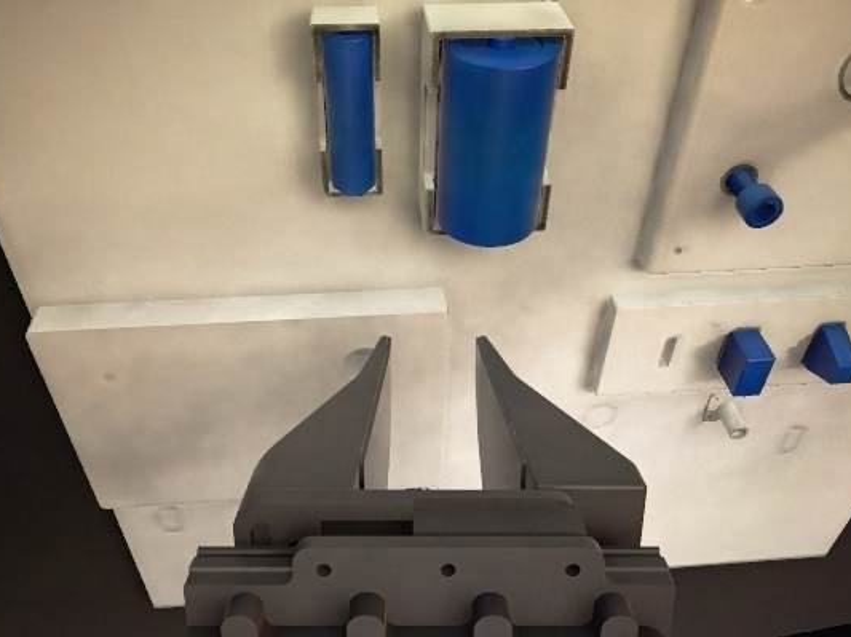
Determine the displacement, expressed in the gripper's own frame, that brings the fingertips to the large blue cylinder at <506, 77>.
1.9 cm to the right, 7.4 cm up, 1.2 cm forward
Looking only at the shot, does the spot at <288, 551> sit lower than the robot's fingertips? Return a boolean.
True
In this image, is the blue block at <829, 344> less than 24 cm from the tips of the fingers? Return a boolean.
True
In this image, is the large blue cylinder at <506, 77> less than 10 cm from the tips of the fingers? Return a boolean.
True
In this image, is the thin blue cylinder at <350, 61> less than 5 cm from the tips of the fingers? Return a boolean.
False
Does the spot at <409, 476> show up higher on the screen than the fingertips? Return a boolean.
False
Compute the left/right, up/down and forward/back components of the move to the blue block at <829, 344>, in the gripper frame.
15.9 cm to the right, 2.9 cm down, 8.5 cm forward
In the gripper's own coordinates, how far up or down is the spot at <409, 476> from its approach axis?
9.9 cm down
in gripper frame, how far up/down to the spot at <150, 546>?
15.4 cm down
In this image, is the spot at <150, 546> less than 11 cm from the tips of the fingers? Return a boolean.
False
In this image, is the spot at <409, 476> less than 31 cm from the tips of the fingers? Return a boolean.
True
